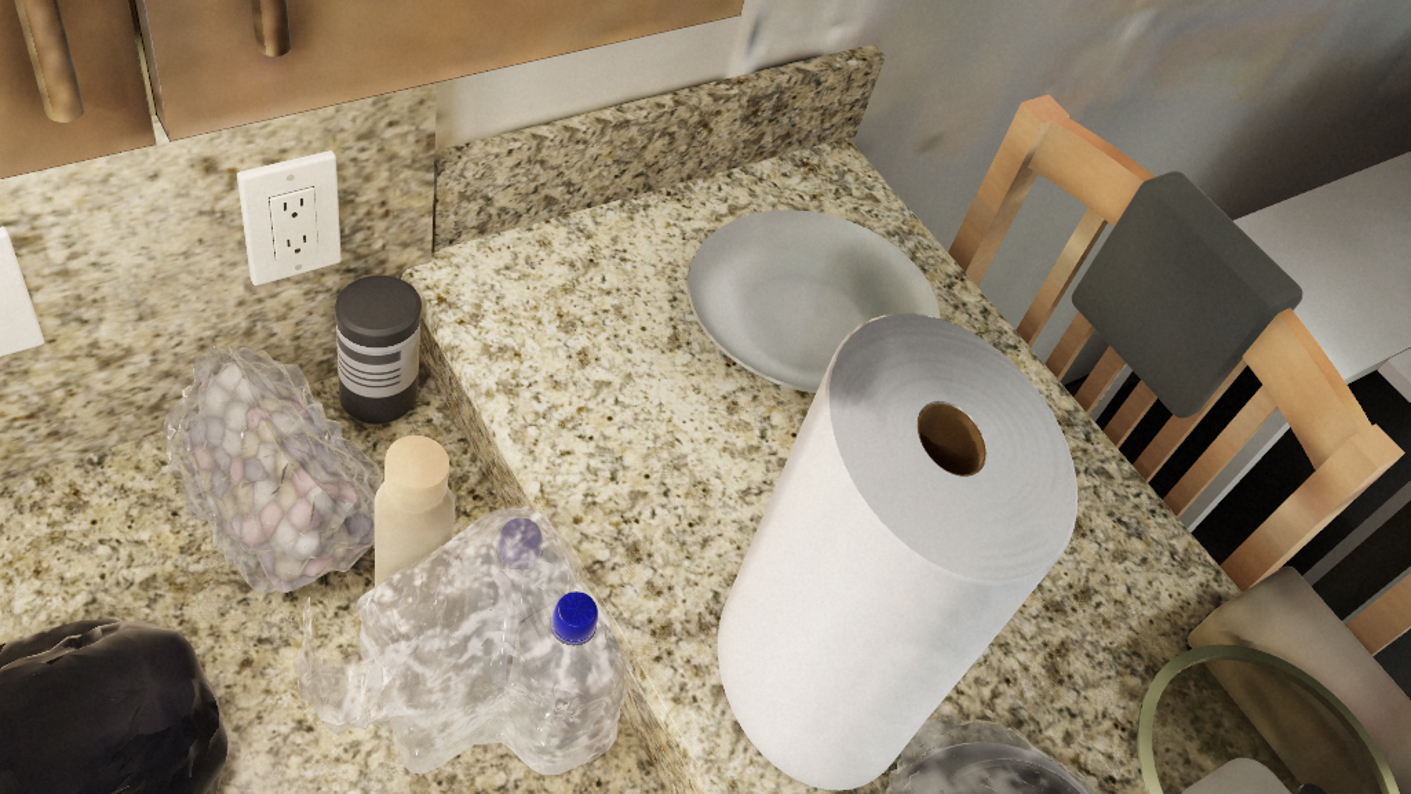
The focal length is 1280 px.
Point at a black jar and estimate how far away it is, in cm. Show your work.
Position in the image: (380, 367)
Edges: (337, 350), (418, 350)
Span in pixels = 418 − 337 = 81 px
True span ≈ 6.5 cm
Depth = focal length × true span / span in pixels = 1280 × 6.5 / 81 = 102.7 cm
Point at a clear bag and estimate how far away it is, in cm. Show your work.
Position in the image: (266, 505)
Edges: (194, 379), (345, 570)
Span in pixels = √((345 − 194)² + (570 − 379)²) = 243 px
True span ≈ 18.7 cm
Depth = focal length × true span / span in pixels = 1280 × 18.7 / 243 = 98.5 cm
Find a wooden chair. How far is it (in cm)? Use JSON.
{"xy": [1359, 456], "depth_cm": 104.8}
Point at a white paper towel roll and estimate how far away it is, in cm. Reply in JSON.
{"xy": [903, 463], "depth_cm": 69.3}
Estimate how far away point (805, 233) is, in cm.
116.3
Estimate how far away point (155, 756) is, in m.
0.794
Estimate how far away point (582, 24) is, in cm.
55.1
